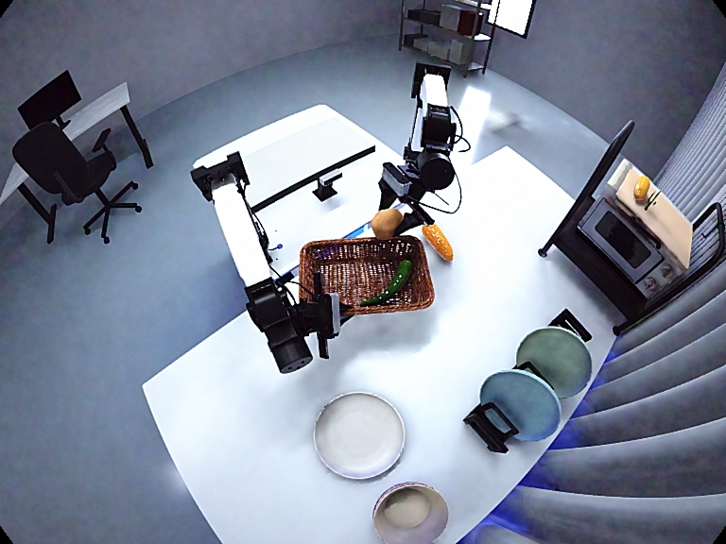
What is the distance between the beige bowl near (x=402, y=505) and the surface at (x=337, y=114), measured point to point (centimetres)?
141.9

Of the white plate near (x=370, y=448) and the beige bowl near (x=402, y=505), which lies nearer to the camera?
beige bowl

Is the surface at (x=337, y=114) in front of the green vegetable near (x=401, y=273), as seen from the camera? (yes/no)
no

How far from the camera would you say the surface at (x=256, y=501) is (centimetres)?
50.9

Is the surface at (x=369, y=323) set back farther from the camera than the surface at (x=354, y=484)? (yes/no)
yes

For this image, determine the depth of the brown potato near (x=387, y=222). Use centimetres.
63.8

